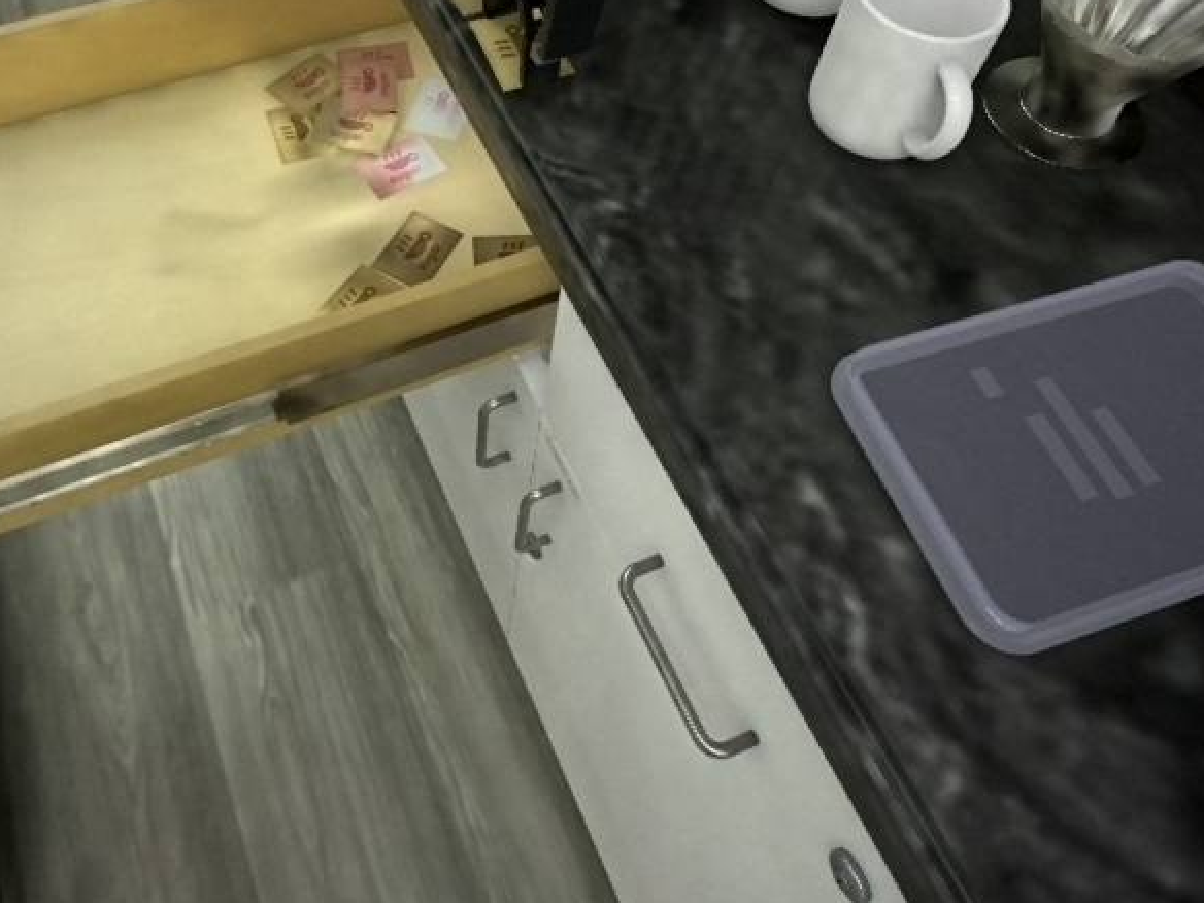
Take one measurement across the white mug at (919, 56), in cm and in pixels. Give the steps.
Real span ~ 7.6 cm
Edge pixels: (833, 24), (974, 77)
Span in pixels = sqrt((974 - 833)**2 + (77 - 24)**2) = 151 px
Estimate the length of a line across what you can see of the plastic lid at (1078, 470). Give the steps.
Real span ~ 15.4 cm
Edge pixels: (1031, 301), (1121, 622)
Span in pixels = sqrt((1121 - 1031)**2 + (622 - 301)**2) = 333 px
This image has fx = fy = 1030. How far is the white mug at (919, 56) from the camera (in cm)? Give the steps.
Depth = focal length * real span / span in pixels = 1030 * 7.6 / 151 = 51.8 cm
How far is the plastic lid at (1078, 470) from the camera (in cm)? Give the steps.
Depth = focal length * real span / span in pixels = 1030 * 15.4 / 333 = 47.6 cm
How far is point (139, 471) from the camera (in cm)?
63.8
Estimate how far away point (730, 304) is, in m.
0.519
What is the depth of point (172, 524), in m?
1.367
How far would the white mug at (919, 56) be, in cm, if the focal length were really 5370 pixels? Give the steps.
Depth = focal length * real span / span in pixels = 5370 * 7.6 / 151 = 270.3 cm
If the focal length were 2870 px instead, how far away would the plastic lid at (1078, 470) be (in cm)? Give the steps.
Depth = focal length * real span / span in pixels = 2870 * 15.4 / 333 = 132.7 cm
